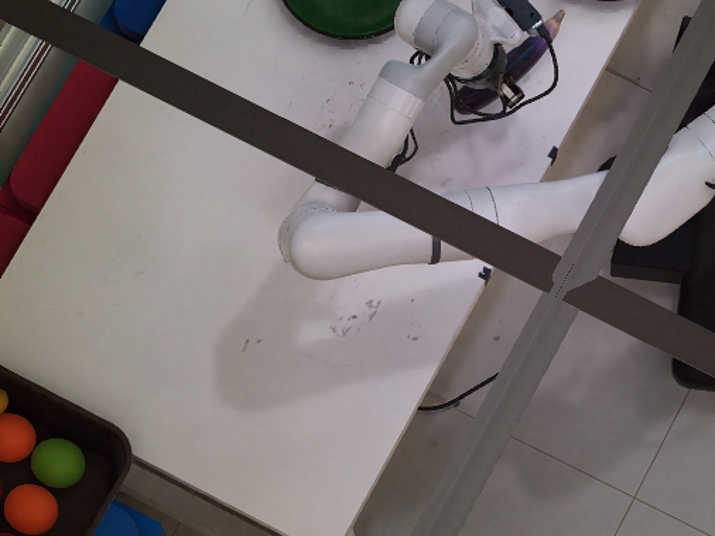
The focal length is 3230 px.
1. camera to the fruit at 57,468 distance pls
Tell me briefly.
Approximately 14.4 feet.
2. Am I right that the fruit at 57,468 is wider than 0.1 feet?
yes
